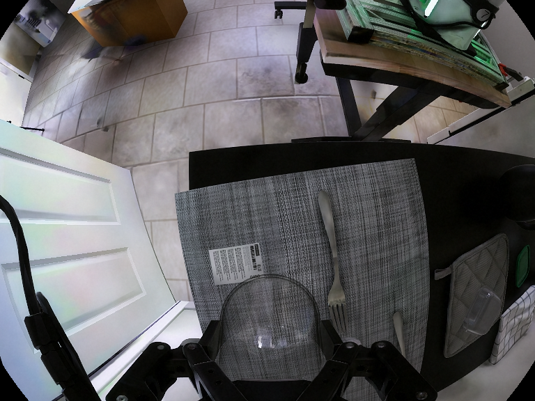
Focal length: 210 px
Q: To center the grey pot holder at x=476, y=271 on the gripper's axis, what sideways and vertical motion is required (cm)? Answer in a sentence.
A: It's 35.7cm right and 1.4cm down in the gripper's frame.
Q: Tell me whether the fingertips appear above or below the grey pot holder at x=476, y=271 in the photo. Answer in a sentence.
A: In the photo, the fingertips are below the grey pot holder at x=476, y=271.
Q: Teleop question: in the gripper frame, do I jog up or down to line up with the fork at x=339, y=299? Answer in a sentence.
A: To aim directly at the fork at x=339, y=299, the end effector must shift, in its own frame, down.
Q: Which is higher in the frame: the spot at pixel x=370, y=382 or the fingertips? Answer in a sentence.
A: The fingertips are higher in the frame.
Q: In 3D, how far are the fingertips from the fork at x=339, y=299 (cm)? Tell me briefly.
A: Approximately 12.4cm.
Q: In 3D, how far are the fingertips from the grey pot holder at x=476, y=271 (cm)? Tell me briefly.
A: Approximately 36.5cm.
